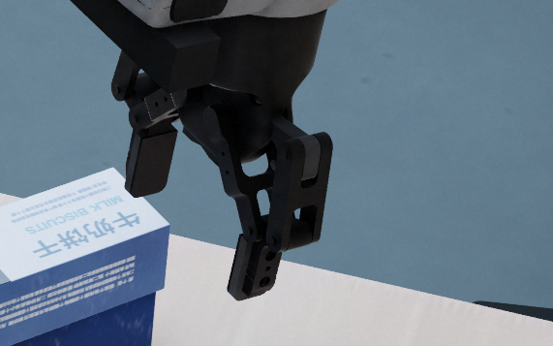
[request] Is the spot at pixel 96,265 more than 2.5 metres from where the picture was taken? Reply YES or NO.
[reply] NO.
[request] Check: the spot at pixel 323,140 nearer than 0.7 metres to camera? Reply YES or NO.
[reply] NO.
[request] Let me know the depth of the spot at pixel 138,266. A rough figure will do.
[reply] From the lens, the spot at pixel 138,266 is about 1.9 metres away.
[request] Would the spot at pixel 157,167 be more than 3 metres from the camera in this shot? Reply YES or NO.
[reply] NO.
[request] At what distance from the camera does the spot at pixel 148,223 appear? A rough figure will do.
[reply] The spot at pixel 148,223 lies at roughly 1.9 metres from the camera.
